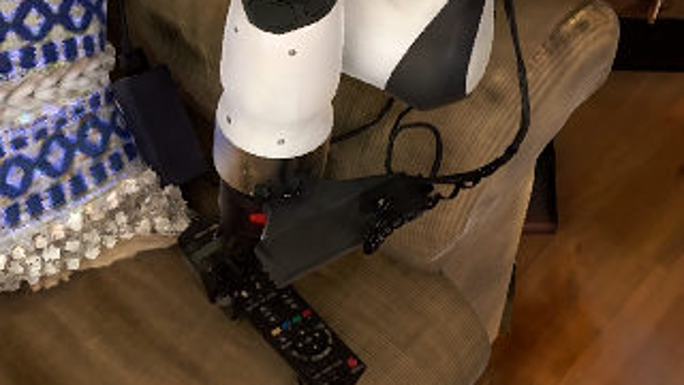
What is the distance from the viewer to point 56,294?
1261 millimetres

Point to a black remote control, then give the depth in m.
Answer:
(272, 311), 1.196 m

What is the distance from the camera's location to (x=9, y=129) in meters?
1.223

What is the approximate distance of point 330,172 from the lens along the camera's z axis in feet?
3.935

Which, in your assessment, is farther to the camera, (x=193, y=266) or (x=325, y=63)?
(x=193, y=266)

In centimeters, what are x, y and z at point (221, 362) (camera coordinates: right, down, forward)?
(-10.5, 14.8, 122.1)

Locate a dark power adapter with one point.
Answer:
(178, 148)

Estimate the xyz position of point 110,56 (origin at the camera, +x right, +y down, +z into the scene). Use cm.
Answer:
(-20.9, -12.3, 127.7)

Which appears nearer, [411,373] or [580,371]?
[411,373]

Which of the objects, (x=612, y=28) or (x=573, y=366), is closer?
(x=612, y=28)

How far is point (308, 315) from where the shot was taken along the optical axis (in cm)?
119.9

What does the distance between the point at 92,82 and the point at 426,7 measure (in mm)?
380

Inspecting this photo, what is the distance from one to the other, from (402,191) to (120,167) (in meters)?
0.315

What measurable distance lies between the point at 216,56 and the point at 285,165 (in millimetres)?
218

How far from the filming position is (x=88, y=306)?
125.3cm

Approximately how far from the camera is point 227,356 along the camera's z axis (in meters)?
1.224

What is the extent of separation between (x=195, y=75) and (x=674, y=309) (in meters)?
0.842

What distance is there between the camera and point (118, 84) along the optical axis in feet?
4.197

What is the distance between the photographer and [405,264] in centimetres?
127.3
